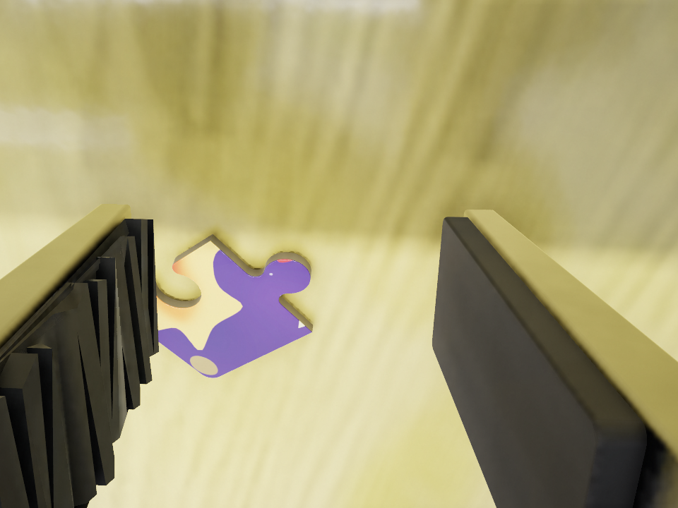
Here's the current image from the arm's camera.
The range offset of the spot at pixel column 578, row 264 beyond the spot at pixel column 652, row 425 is 0.082 m.
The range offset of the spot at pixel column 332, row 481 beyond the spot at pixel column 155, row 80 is 0.077 m.
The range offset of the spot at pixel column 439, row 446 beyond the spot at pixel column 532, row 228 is 0.047 m.
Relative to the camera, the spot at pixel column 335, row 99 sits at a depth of 0.102 m.
